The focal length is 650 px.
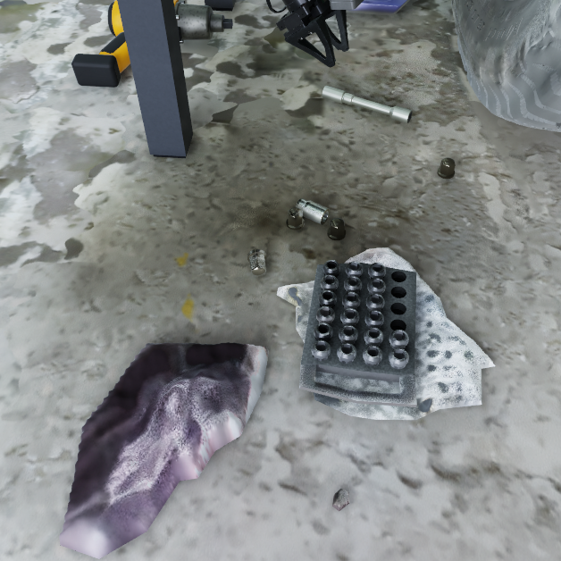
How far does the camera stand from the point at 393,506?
636mm

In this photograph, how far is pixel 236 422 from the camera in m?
0.673

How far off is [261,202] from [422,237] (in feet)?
0.758

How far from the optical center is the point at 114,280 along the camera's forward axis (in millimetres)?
833

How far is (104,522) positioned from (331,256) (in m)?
0.424

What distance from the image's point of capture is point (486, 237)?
871 mm

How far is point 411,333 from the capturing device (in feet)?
2.440

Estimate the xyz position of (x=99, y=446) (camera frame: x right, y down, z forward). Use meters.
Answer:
(-0.182, 0.167, 0.655)

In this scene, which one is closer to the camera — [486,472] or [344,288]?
[486,472]

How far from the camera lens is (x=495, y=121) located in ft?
3.407

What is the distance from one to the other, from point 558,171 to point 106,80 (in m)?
0.743

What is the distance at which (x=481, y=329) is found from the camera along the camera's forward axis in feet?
2.536

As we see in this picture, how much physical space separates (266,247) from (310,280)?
0.268ft

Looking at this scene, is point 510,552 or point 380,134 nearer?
point 510,552

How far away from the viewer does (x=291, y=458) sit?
0.671 metres

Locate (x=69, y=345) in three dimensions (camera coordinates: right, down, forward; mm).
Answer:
(-250, 77, 769)

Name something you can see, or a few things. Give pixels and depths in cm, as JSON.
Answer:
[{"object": "silver socket extension bar", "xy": [396, 113], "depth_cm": 102.8}, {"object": "dark purple rag", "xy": [208, 391], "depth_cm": 67.5}]

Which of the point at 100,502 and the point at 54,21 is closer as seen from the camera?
the point at 100,502
